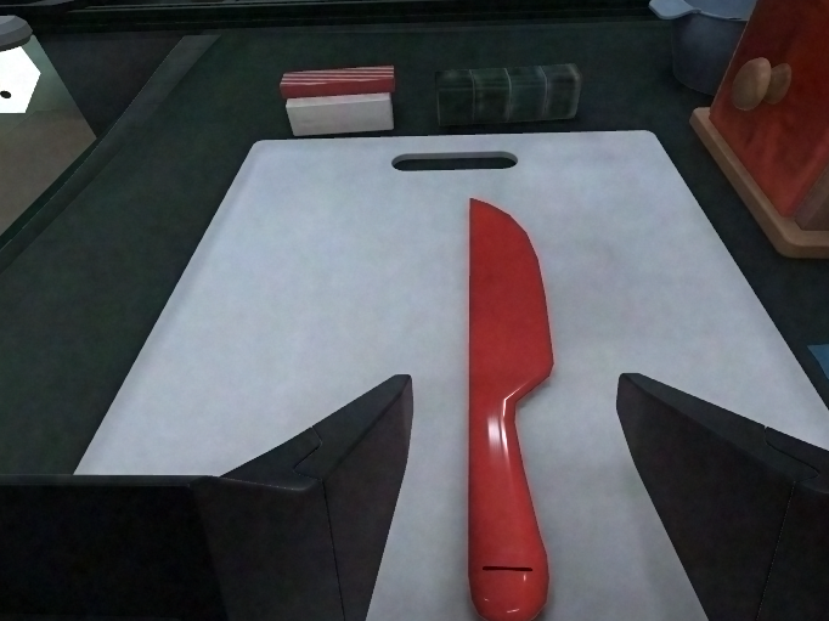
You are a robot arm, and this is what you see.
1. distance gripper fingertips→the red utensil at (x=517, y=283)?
10.3 centimeters.
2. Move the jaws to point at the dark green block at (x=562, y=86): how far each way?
5.1 centimeters to the right / 10.5 centimeters up.
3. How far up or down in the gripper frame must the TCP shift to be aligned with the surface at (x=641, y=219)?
2.5 centimeters up.
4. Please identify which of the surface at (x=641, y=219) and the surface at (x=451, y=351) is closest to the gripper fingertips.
The surface at (x=451, y=351).
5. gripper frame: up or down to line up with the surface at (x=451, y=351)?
Down.
